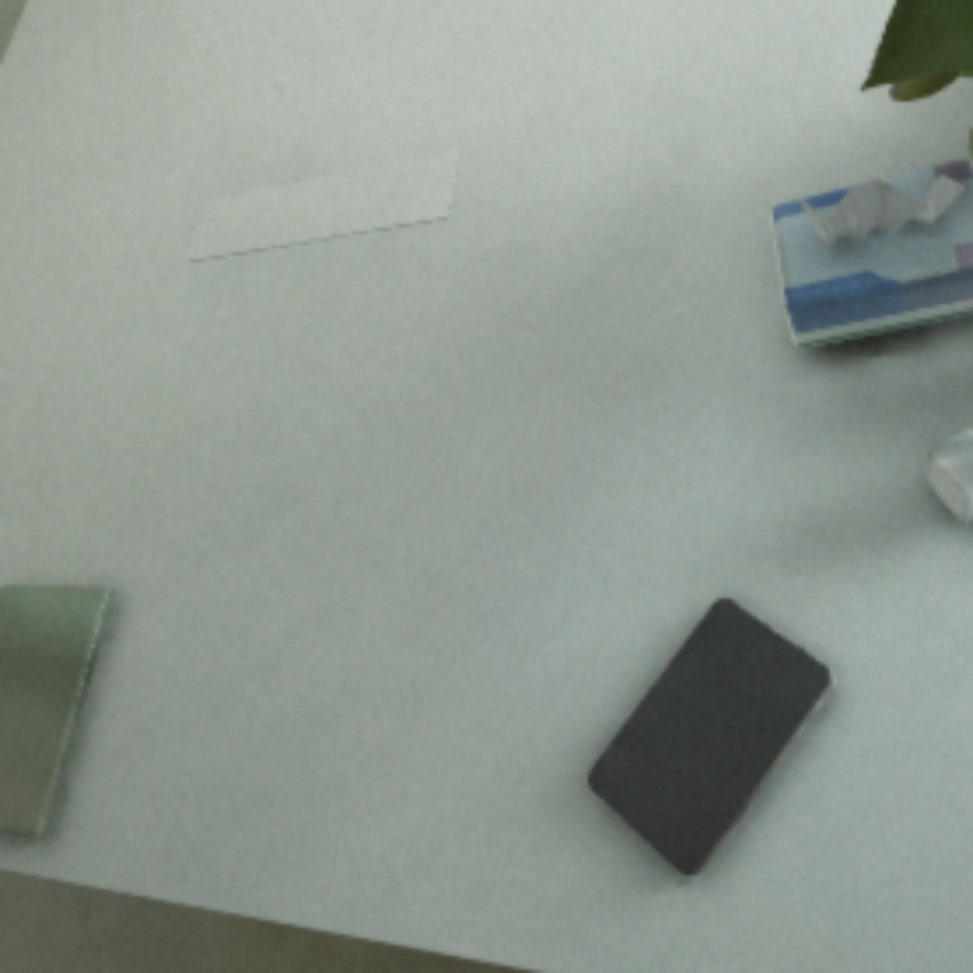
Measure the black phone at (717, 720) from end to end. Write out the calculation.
Real size ~ 14.3 cm
Edge pixels: (637, 832), (780, 633)
Size in pixels = sqrt((780 - 637)**2 + (832 - 633)**2) = 245 px
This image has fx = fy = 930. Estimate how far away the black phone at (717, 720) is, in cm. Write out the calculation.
Distance from the camera = focal length * real size / size in pixels = 930 * 14.3 / 245 = 54.3 cm
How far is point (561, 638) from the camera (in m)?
0.619
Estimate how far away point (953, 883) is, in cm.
48.2
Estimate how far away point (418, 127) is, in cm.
88.0
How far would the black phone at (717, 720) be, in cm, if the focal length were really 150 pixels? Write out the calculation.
Distance from the camera = focal length * real size / size in pixels = 150 * 14.3 / 245 = 8.8 cm
